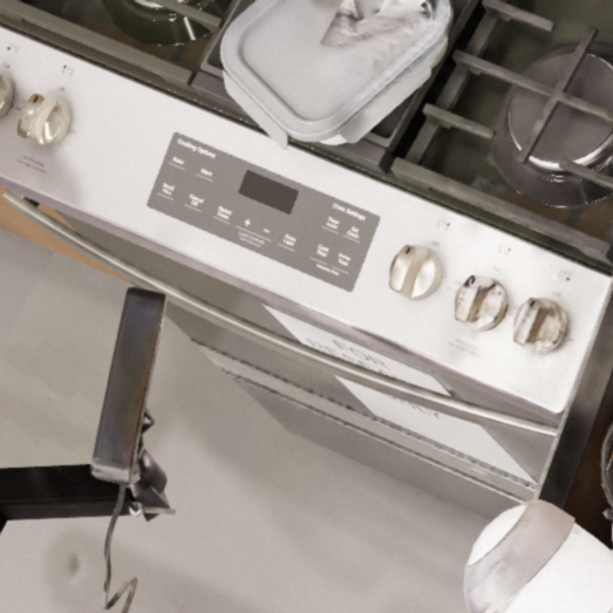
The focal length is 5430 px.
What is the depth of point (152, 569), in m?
6.149
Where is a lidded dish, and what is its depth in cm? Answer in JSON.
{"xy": [312, 88], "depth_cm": 507.7}
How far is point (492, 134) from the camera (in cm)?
506.7
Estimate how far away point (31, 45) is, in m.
5.295
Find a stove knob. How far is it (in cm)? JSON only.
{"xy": [474, 305], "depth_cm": 502.3}
